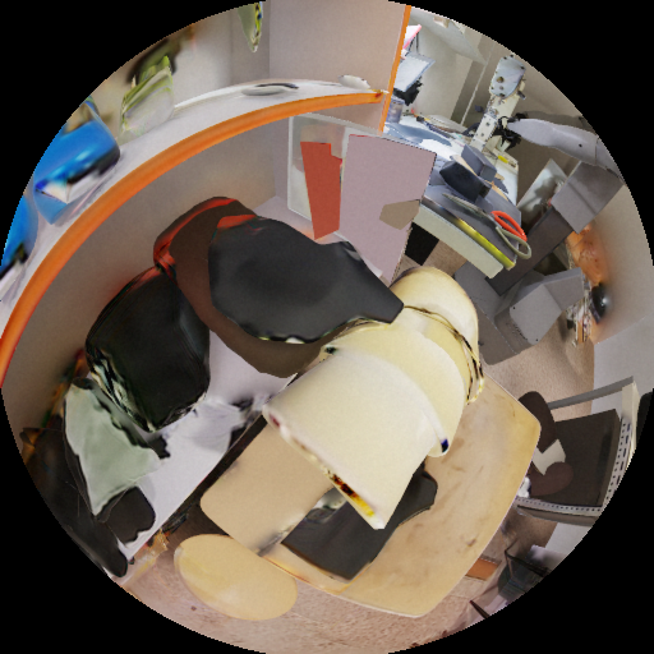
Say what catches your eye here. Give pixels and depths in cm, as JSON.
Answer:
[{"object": "wooden furniture", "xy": [464, 530], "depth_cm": 28.8}, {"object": "red flat panel", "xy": [319, 170], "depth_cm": 29.2}, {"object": "white sewing machine", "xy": [486, 133], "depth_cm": 42.0}, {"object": "cream roll", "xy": [388, 378], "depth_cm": 19.1}]

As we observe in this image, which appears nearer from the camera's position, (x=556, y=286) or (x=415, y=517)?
(x=415, y=517)

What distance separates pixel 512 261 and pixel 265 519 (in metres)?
0.61

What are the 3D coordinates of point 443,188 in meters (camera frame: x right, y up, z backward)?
(0.213, 0.253, -0.327)

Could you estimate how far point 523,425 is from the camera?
1.251 feet

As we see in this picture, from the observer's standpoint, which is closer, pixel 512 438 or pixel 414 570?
pixel 414 570

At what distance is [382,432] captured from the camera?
0.504 ft

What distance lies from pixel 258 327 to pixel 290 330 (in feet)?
0.12

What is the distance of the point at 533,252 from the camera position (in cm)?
63.1

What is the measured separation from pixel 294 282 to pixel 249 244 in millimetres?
91

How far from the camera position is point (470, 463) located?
1.159 ft

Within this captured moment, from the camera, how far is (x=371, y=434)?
0.15 m

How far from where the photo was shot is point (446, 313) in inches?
10.89

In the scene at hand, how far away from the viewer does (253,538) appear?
277mm

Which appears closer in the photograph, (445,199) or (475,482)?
(445,199)

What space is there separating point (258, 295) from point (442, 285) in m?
0.27

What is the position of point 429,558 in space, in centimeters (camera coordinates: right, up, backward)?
(21.4, -48.4, -26.4)

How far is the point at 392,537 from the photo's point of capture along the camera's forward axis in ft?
0.96
